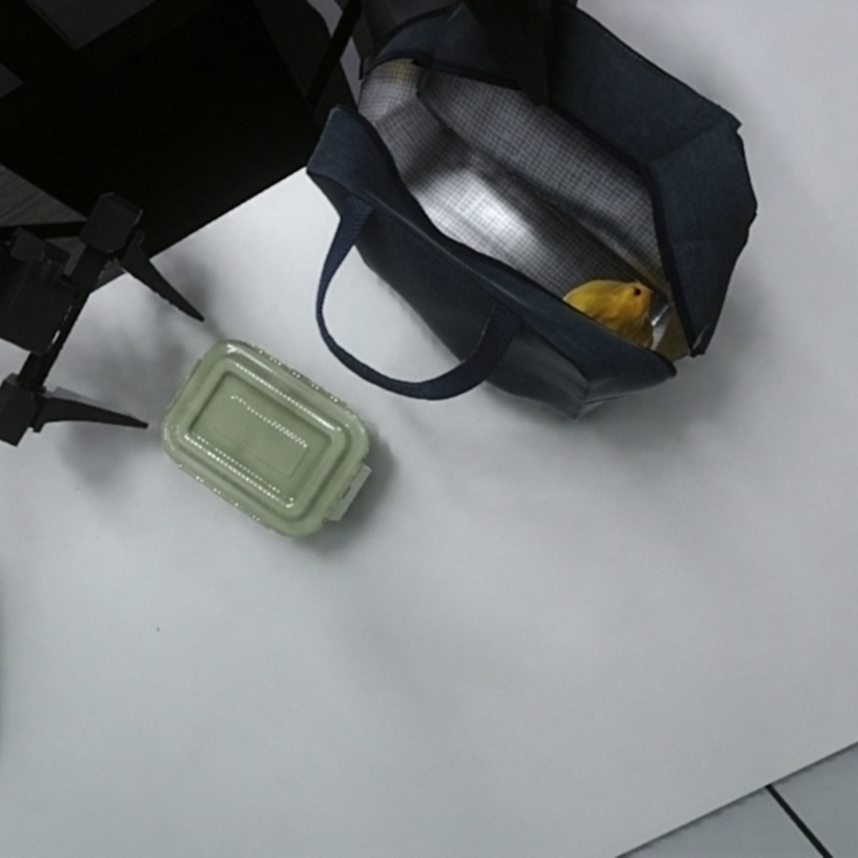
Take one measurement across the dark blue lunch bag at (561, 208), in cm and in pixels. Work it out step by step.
True size ≈ 25.3 cm
Opposite edges: (308, 176), (749, 233)
Size in pixels = √((749 - 308)² + (233 - 176)²) = 445 px
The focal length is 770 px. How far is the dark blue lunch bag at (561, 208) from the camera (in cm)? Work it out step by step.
Depth = focal length · true size / size in pixels = 770 · 25.3 / 445 = 43.8 cm
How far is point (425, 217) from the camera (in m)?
0.46
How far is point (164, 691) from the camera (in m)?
0.60
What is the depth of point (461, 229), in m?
0.59
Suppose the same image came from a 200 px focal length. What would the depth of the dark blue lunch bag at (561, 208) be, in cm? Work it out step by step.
Depth = focal length · true size / size in pixels = 200 · 25.3 / 445 = 11.4 cm
